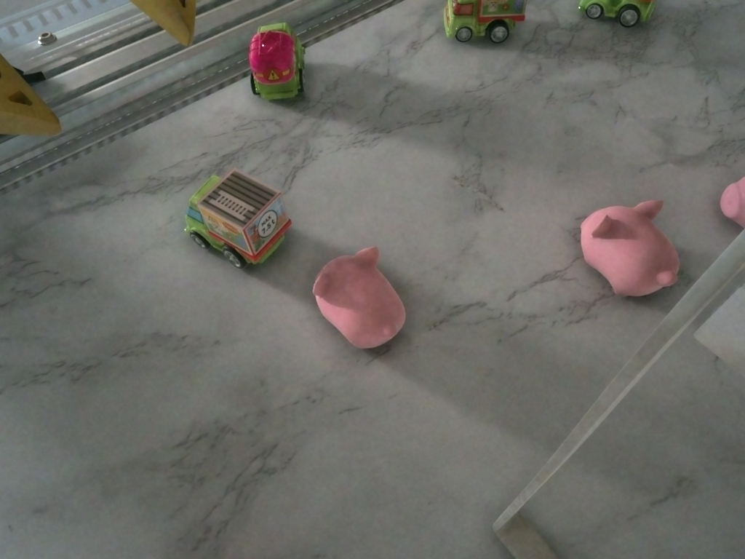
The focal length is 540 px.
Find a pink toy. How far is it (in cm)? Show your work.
Pixel: (360, 287)
Endpoints: (339, 256), (378, 345)
Span in pixels = √((378 - 339)² + (345 - 256)²) = 97 px
Physical span ≈ 4.2 cm
Depth = focal length × physical span / span in pixels = 540 × 4.2 / 97 = 23.4 cm
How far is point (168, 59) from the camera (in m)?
0.357
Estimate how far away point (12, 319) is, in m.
0.252
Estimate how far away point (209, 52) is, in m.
0.364
